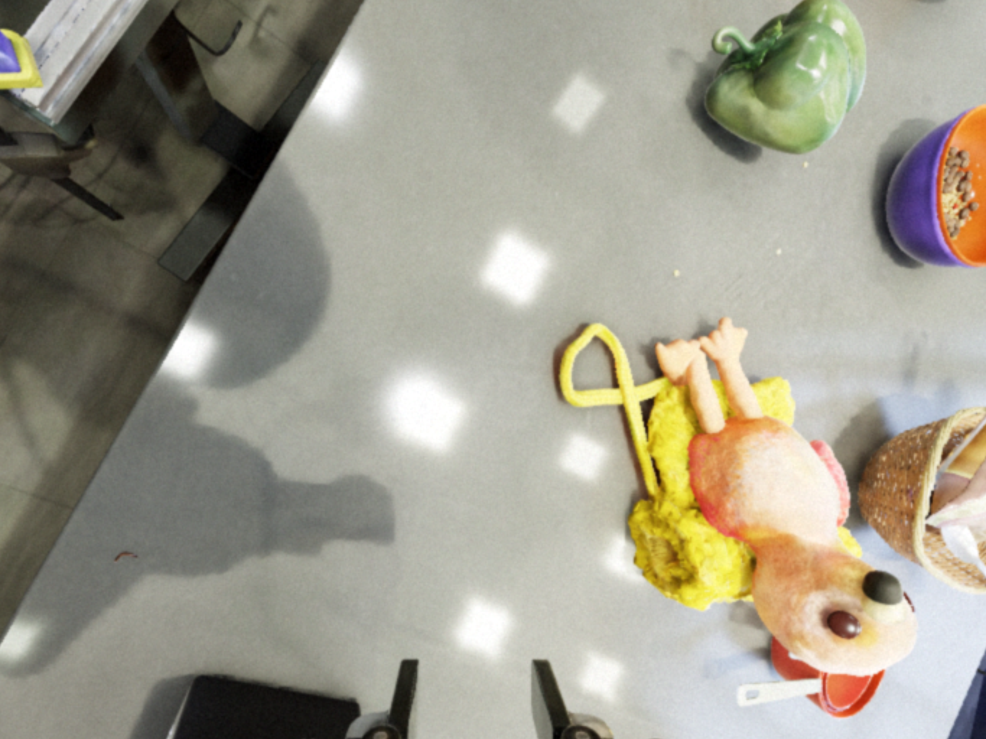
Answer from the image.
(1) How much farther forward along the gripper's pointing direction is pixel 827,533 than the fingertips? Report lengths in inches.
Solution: Estimated 4.2 in.
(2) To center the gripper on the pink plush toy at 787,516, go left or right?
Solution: Right for the pink plush toy at 787,516.
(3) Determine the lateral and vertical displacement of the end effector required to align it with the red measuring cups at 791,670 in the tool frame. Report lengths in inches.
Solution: Move 11.9 in right and 5.4 in down.
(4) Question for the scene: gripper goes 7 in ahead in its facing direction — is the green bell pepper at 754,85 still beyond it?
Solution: no
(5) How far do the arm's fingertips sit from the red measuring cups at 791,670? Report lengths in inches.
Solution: About 16.0 in straight-line.
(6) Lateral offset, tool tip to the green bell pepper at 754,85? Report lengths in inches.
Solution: 7.7 in right, roughly.
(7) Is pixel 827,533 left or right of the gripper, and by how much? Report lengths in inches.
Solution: For pixel 827,533: 9.1 in right.
